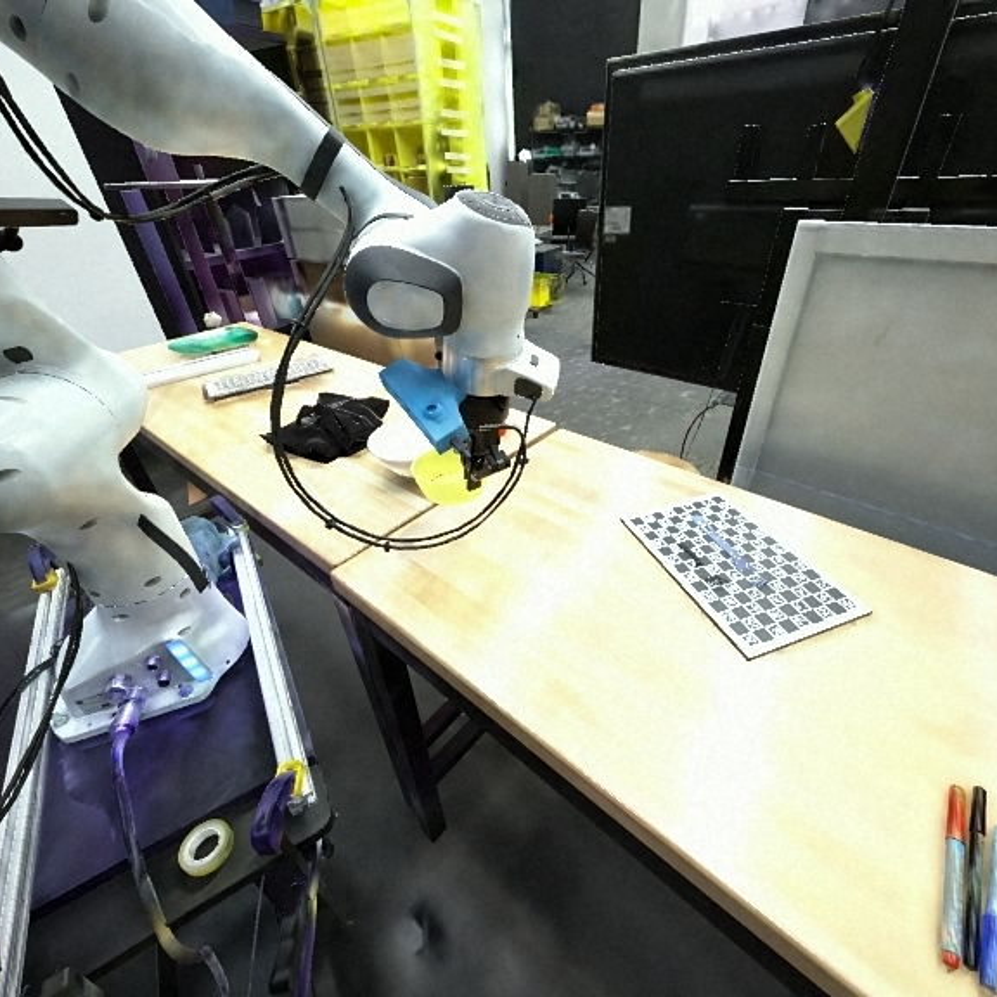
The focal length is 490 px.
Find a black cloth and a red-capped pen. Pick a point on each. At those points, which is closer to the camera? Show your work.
Black cloth: at (328, 424), depth ≈ 101.9 cm
Red-capped pen: at (956, 933), depth ≈ 37.4 cm
Depths: 37.4 < 101.9
Closer to the camera: red-capped pen
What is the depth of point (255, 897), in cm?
109.6
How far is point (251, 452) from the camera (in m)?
1.06
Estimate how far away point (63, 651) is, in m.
0.58
